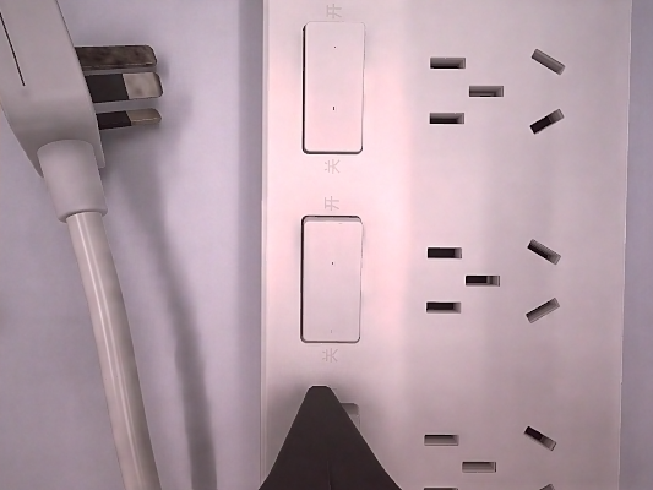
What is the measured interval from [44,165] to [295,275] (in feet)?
0.208

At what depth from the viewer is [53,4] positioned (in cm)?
7.4

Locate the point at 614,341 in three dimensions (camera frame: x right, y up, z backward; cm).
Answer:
(6.8, -2.3, -8.7)

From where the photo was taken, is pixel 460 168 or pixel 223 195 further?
pixel 223 195

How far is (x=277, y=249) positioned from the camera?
0.081 meters

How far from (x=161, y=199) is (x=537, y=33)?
107mm

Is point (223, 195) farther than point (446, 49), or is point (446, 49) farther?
point (223, 195)

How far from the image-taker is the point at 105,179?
10.3 cm

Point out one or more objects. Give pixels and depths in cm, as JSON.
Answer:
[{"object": "white power cord", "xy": [52, 116], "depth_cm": 7.1}]

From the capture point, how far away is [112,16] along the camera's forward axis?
0.335ft

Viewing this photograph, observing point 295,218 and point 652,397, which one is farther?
point 652,397

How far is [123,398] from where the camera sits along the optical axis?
7.7 cm

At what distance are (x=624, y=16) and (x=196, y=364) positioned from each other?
0.143m

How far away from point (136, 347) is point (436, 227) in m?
0.094

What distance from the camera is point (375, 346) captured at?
0.083 meters

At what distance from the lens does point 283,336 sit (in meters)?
0.082

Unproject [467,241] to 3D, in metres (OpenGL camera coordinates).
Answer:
(0.033, 0.001, -0.084)

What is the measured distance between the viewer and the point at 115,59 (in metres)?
0.093
